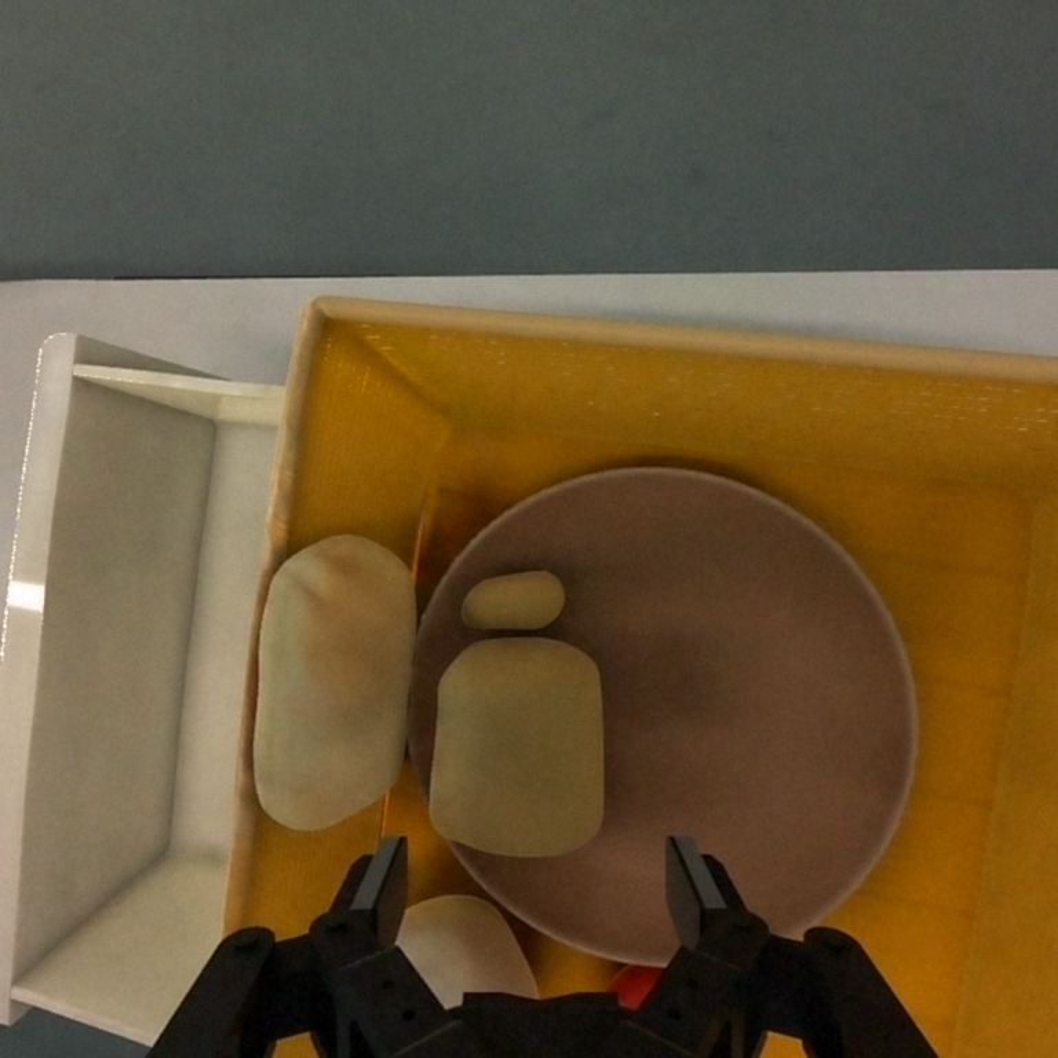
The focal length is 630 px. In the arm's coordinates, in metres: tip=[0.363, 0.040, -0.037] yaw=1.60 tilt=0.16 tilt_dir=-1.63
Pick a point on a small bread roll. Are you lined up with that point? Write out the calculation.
Small bread roll: at (492, 597)
Where the gripper would land: (551, 806)
Error right in the picture ≈ -0.026 m
Error up in the picture ≈ 0.073 m
Picture right, in the arm's axes = (cos(yaw), sin(yaw)) = (cos(1.60), sin(1.60)) = (-0.029, 1.000)
Picture up, in the arm's axes = (-sin(yaw), cos(yaw)) = (-1.000, -0.029)
Move = error right × picture right + error up × picture up = -0.026 × (-0.029, 1.000) + 0.073 × (-1.000, -0.029) = (-0.072, -0.028) m
Goal = tip + move = (0.363, 0.040) + (-0.072, -0.028) = (0.291, 0.012) m
Length of the move = √((-0.072)² + (-0.028)²) = 0.077 m
Lined up (within 0.02 m)? 0.077 ≥ 0.02, so no
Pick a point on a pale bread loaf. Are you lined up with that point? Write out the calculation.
Pale bread loaf: at (314, 670)
Where the gripper would land: (551, 806)
Error right in the picture ≈ -0.085 m
Error up in the picture ≈ 0.049 m
Picture right, in the arm's axes = (cos(yaw), sin(yaw)) = (cos(1.60), sin(1.60)) = (-0.029, 1.000)
Picture up, in the arm's axes = (-sin(yaw), cos(yaw)) = (-1.000, -0.029)
Move = error right × picture right + error up × picture up = -0.085 × (-0.029, 1.000) + 0.049 × (-1.000, -0.029) = (-0.047, -0.086) m
Goal = tip + move = (0.363, 0.040) + (-0.047, -0.086) = (0.316, -0.046) m
Length of the move = √((-0.047)² + (-0.086)²) = 0.098 m
Lined up (within 0.02 m)? 0.098 ≥ 0.02, so no
